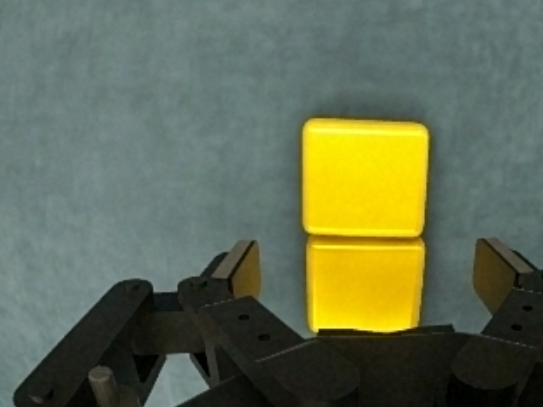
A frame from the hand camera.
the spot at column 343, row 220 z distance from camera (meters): 0.208
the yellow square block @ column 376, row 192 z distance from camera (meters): 0.201
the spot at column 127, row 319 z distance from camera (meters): 0.088
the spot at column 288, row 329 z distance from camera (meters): 0.076
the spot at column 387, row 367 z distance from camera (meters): 0.069
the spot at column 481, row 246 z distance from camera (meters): 0.129
